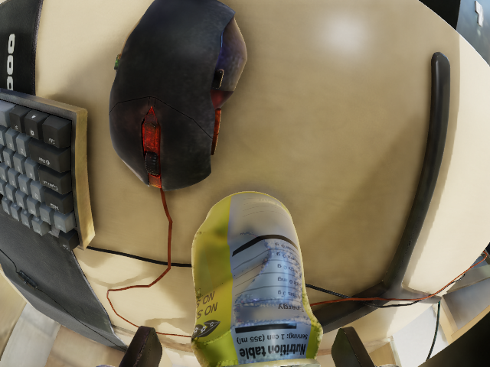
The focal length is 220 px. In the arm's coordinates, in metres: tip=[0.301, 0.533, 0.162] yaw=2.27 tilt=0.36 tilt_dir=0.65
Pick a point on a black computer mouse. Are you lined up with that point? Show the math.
Black computer mouse: pixel (197, 55)
Going straight down, the gripper lands at: (248, 227)
Error right in the image ≈ -0.021 m
Error up in the image ≈ 0.116 m
Image right, in the arm's axes = (cos(yaw), sin(yaw)) = (cos(2.27), sin(2.27)) = (-0.644, 0.765)
Image up, in the arm's axes = (-sin(yaw), cos(yaw)) = (-0.765, -0.644)
Move = error right · image right + error up · image up = -0.021 · (-0.644, 0.765) + 0.116 · (-0.765, -0.644) = (-0.075, -0.091) m
New position = tip + move = (0.301, 0.533) + (-0.075, -0.091) = (0.226, 0.442) m
Length of the move = √((-0.075)² + (-0.091)²) = 0.118 m
Lined up (within 0.02 m)? 0.118 ≥ 0.02, so no
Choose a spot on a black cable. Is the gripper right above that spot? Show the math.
Black cable: pixel (162, 262)
Going straight down, the gripper lands at: (248, 227)
Error right in the image ≈ -0.086 m
Error up in the image ≈ -0.059 m
Image right, in the arm's axes = (cos(yaw), sin(yaw)) = (cos(2.27), sin(2.27)) = (-0.644, 0.765)
Image up, in the arm's axes = (-sin(yaw), cos(yaw)) = (-0.765, -0.644)
Move = error right · image right + error up · image up = -0.086 · (-0.644, 0.765) + (-0.059) · (-0.765, -0.644) = (0.101, -0.028) m
New position = tip + move = (0.301, 0.533) + (0.101, -0.028) = (0.402, 0.505) m
Length of the move = √(0.101² + (-0.028)²) = 0.105 m
Lined up (within 0.02 m)? 0.105 ≥ 0.02, so no
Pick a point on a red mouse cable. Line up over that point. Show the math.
Red mouse cable: pixel (169, 245)
Going straight down, the gripper lands at: (248, 227)
Error right in the image ≈ -0.068 m
Error up in the image ≈ -0.025 m
Image right, in the arm's axes = (cos(yaw), sin(yaw)) = (cos(2.27), sin(2.27)) = (-0.644, 0.765)
Image up, in the arm's axes = (-sin(yaw), cos(yaw)) = (-0.765, -0.644)
Move = error right · image right + error up · image up = -0.068 · (-0.644, 0.765) + (-0.025) · (-0.765, -0.644) = (0.063, -0.036) m
New position = tip + move = (0.301, 0.533) + (0.063, -0.036) = (0.364, 0.497) m
Length of the move = √(0.063² + (-0.036)²) = 0.073 m
Already lined up (within 0.02 m)? 0.073 ≥ 0.02, so no
